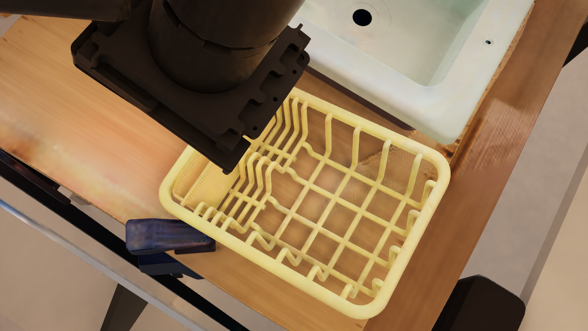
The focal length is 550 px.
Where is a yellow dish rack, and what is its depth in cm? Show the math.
Pixel: (204, 177)
Edges: (262, 267), (343, 109)
Span in pixels = sqrt((343 - 262)**2 + (267 - 109)**2) = 178 px
Real span ~ 13.1 cm
Distance = focal length * real span / span in pixels = 550 * 13.1 / 178 = 40.5 cm
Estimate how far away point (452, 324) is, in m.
0.451
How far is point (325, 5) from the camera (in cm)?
47.5
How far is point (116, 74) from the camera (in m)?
0.279
